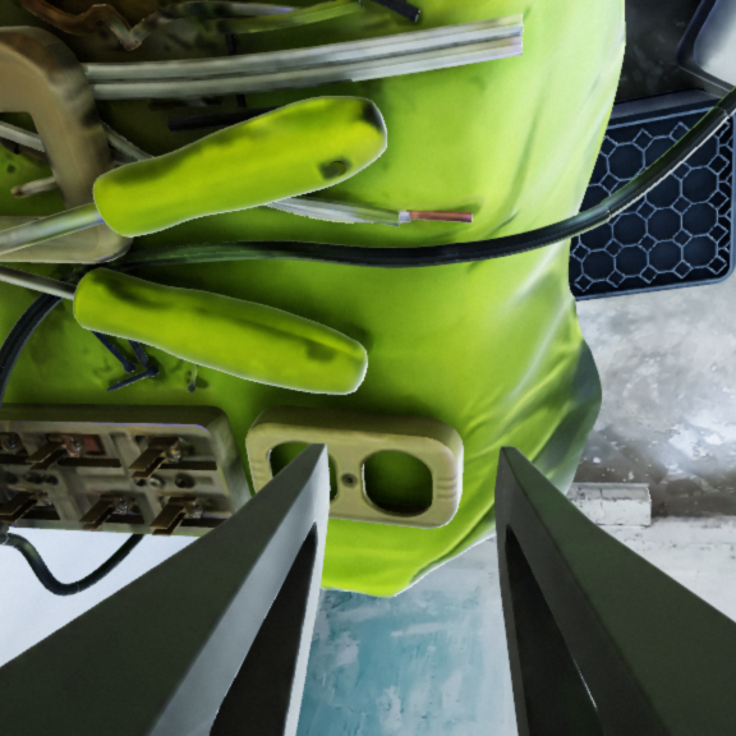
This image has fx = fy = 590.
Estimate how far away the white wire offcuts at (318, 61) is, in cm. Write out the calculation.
Physical size ≈ 13.1 cm
Opposite edges: (90, 87), (521, 38)
Size in pixels = √((521 - 90)² + (87 - 38)²) = 434 px
Depth = focal length × physical size / size in pixels = 590 × 13.1 / 434 = 17.8 cm
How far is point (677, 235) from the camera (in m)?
1.050
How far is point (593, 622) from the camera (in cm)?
6.0
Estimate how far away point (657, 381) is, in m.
1.415
